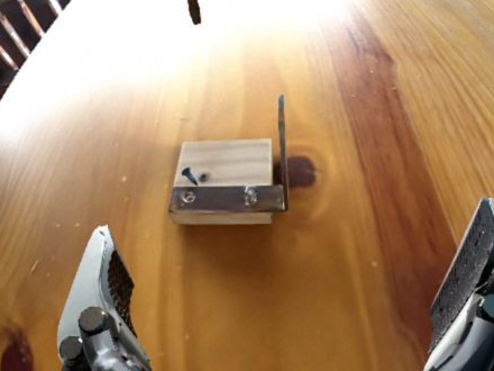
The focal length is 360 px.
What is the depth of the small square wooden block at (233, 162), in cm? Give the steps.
Physical span: about 5.3 cm
Edges: (178, 164), (272, 161)
Apparent span = sqrt((272 - 178)^2 + (164 - 161)^2) = 94 px
Distance = focal length * physical span / apparent span = 360 * 5.3 / 94 = 20.3 cm
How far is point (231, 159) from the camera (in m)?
0.196
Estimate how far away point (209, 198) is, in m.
0.178
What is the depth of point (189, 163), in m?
0.196
